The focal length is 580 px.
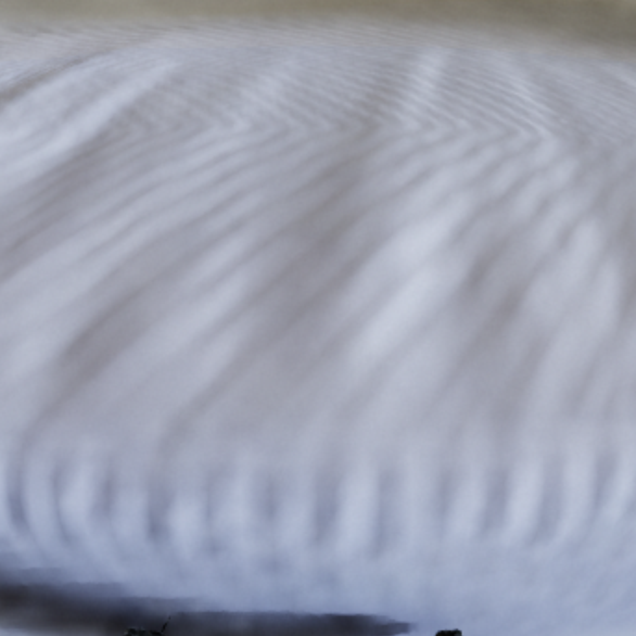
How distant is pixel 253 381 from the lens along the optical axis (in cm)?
7.2

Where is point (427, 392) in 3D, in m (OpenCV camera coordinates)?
(0.013, 0.009, 0.070)

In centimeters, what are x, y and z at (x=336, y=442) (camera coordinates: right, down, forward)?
(0.2, 1.4, 6.5)

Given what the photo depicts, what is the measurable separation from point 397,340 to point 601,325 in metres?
0.030

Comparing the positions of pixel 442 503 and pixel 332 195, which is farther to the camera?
pixel 332 195

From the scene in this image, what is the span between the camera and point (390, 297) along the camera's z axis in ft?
0.263

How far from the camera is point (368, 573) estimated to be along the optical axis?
0.067 m

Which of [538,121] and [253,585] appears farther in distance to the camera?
[538,121]

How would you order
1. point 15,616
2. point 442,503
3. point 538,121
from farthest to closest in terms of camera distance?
point 538,121 > point 15,616 > point 442,503

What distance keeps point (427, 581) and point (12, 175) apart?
109 millimetres

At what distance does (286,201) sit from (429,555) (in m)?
0.063

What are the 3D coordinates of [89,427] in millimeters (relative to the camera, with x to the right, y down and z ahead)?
(-28, 14, 67)

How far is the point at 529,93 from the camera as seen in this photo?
13.8cm

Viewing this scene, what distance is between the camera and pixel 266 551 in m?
0.064

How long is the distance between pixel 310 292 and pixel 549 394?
0.035 m

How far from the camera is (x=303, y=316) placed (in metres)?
0.079

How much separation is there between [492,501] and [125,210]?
7.5 cm

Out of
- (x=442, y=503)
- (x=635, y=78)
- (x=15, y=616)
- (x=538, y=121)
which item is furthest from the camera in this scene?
(x=635, y=78)

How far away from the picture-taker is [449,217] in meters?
0.095

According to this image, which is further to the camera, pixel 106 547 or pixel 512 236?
pixel 512 236

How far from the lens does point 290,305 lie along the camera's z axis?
81 mm

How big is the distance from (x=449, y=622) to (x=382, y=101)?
0.109 metres

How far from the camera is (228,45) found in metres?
0.175
